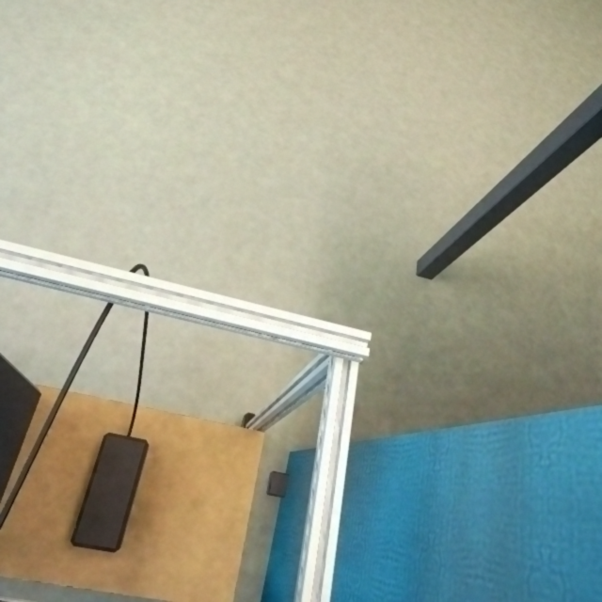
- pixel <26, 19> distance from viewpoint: 114.2cm.
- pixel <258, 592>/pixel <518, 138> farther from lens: Pixel <518, 138>.
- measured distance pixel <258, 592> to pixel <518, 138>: 126.7cm.
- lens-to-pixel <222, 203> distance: 109.4cm.
